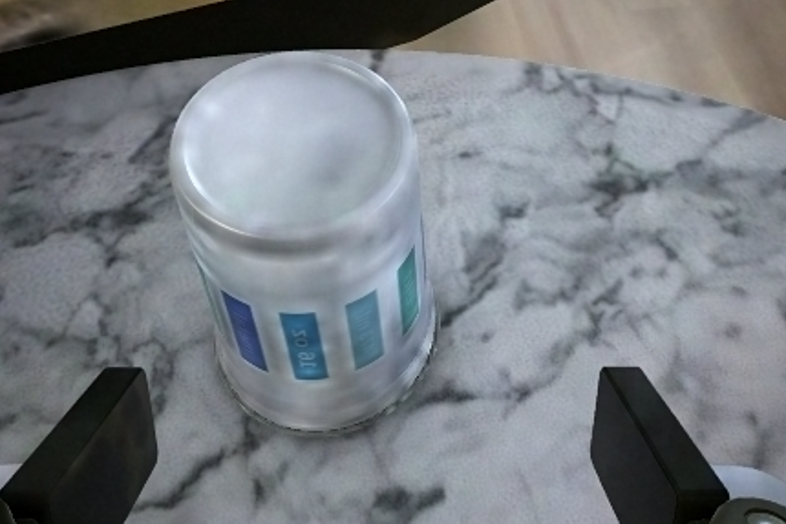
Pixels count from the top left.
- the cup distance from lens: 18.5 centimeters
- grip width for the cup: 6.6 centimeters
